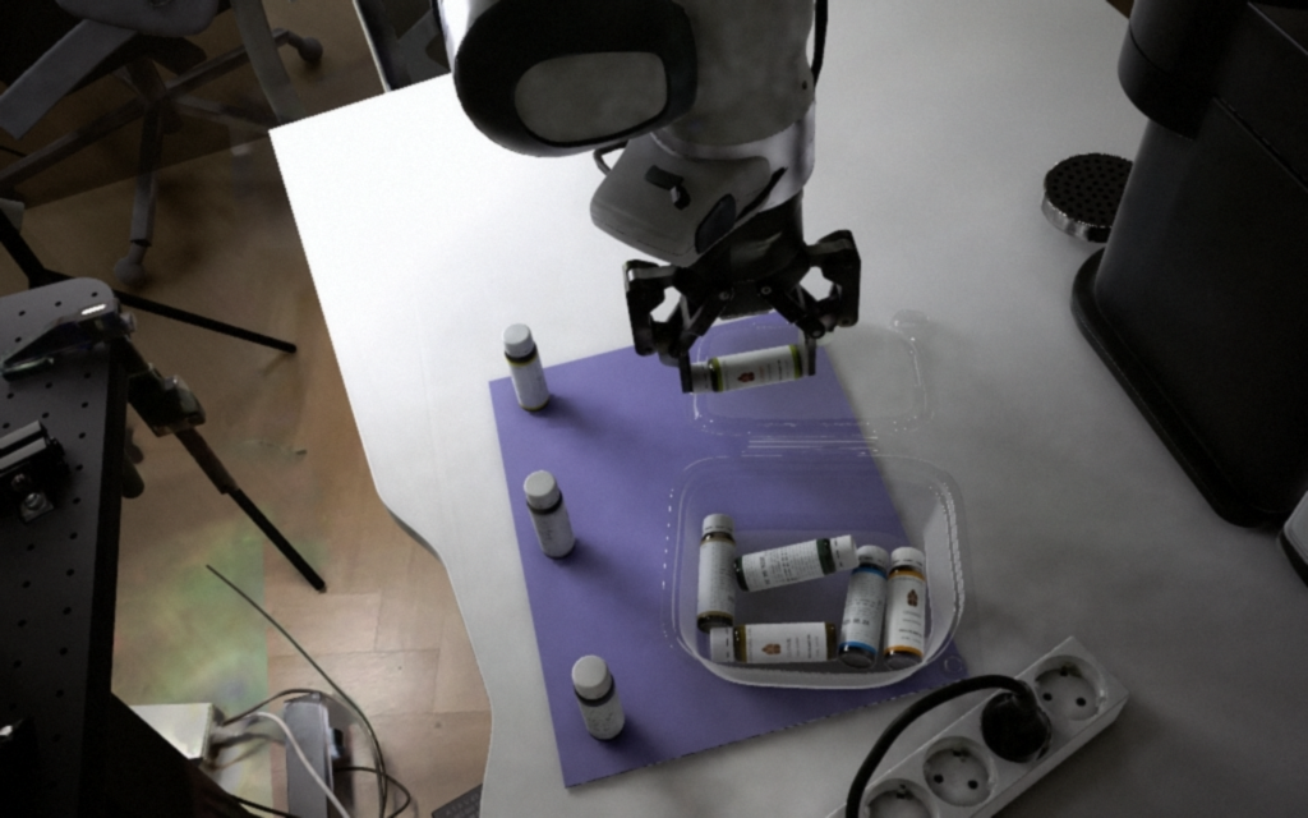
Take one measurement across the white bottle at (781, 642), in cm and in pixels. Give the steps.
Actual size ≈ 6.3 cm
Edges: (733, 644), (836, 641)
Size in pixels = √((836 - 733)² + (644 - 641)²) = 103 px
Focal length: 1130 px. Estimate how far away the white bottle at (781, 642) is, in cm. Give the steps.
Depth = focal length × actual size / size in pixels = 1130 × 6.3 / 103 = 69.1 cm
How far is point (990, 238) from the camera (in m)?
0.93
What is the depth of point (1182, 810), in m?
0.64
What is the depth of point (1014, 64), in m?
1.06
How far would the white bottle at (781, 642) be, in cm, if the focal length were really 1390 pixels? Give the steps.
Depth = focal length × actual size / size in pixels = 1390 × 6.3 / 103 = 85.0 cm
